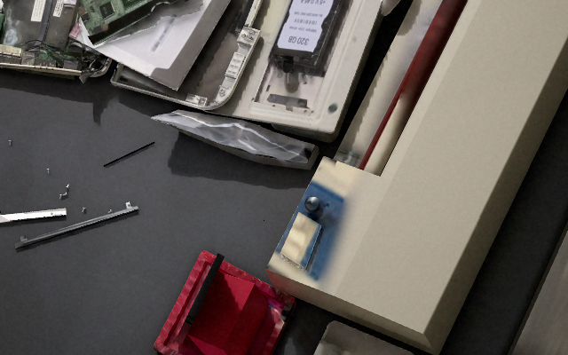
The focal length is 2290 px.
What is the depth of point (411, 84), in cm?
240.1
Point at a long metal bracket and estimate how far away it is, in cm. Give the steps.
Location: (20, 244)
Opposite edges: (15, 244), (137, 205)
Size in the image = sqrt((137 - 15)^2 + (244 - 205)^2) = 128 px
Physical size ≈ 14.1 cm
Distance = focal length * physical size / size in the image = 2290 * 14.1 / 128 = 252.3 cm
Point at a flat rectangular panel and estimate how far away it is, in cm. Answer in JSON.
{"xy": [169, 47], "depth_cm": 251.0}
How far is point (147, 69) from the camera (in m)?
2.505
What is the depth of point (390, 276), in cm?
232.2
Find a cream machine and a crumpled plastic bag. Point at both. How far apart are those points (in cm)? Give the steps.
Cream machine: at (422, 232), depth ≈ 233.1 cm
Crumpled plastic bag: at (224, 135), depth ≈ 247.4 cm
Gap across the image ≈ 22.9 cm
Depth gap = 247.4 - 233.1 = 14.3 cm
Total distance = sqrt(gap across the image^2 + depth gap^2) = sqrt(22.9^2 + 14.3^2) = 27.0 cm
